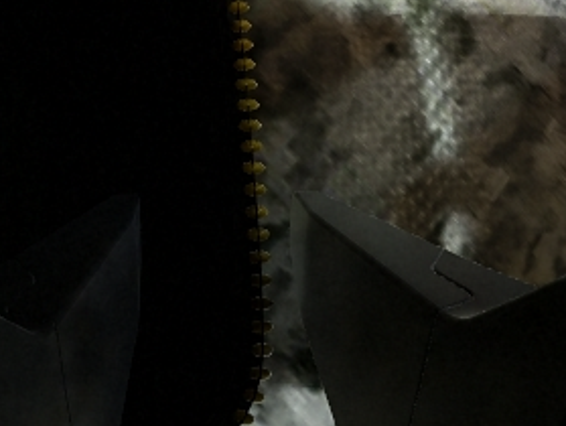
How far does the spot at pixel 540,74 lie from the point of view of this shot? That's 13.7 cm.
How far does the spot at pixel 496,193 lie from the point of view of this shot? That's 13.1 cm.
How far does the spot at pixel 82,187 lie from the point of view of this shot? That's 11.5 cm.
